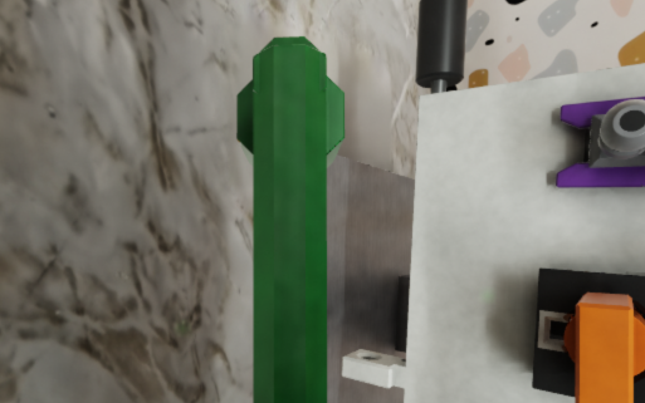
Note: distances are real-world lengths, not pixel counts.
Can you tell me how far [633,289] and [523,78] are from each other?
0.38m

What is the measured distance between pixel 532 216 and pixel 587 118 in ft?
0.12

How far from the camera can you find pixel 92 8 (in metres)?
0.15

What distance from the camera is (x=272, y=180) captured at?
8.2cm

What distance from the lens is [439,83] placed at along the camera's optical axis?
8.12 inches

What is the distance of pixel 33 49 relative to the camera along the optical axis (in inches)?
5.38

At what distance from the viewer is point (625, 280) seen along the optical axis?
0.15m

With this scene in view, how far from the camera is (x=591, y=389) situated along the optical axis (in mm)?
122

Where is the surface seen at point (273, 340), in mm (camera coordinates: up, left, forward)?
(-26, 10, 78)

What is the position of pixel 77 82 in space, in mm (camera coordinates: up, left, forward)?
(41, 87, 149)

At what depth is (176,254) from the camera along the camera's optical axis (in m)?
0.19

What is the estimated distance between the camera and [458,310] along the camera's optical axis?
0.19 m
